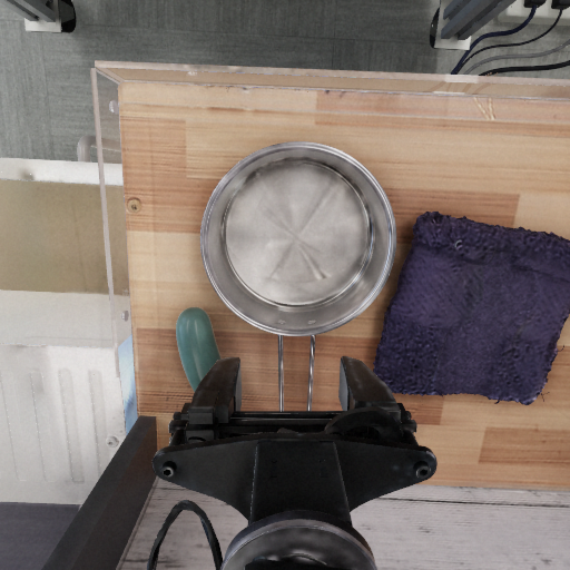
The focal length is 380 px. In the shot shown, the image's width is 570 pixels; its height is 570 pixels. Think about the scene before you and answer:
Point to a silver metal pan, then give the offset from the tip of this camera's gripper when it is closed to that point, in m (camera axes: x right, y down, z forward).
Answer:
(268, 253), offset (-0.013, -0.067, 0.021)

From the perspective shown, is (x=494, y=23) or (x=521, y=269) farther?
(x=494, y=23)

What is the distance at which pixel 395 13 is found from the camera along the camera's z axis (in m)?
0.644

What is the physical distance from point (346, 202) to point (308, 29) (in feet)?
1.914

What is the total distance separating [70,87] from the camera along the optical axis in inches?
26.60

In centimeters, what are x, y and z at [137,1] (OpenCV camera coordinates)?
(-24.7, -47.5, 64.1)

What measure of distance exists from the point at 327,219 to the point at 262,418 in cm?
11.5

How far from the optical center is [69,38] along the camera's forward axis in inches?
25.80

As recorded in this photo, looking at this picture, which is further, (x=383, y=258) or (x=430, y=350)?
(x=430, y=350)

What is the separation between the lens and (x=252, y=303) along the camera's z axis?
0.221 meters

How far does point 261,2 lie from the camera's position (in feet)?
2.101

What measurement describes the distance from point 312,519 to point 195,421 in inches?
2.82

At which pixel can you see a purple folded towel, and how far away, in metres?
[448,301], 0.219 metres

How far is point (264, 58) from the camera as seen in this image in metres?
0.663

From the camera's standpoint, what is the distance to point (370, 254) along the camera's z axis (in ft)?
0.727

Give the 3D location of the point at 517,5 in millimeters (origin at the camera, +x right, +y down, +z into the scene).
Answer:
(372, -448, 612)

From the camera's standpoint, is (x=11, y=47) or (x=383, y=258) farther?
(x=11, y=47)

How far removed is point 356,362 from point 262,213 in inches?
3.81

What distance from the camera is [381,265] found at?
0.202 meters
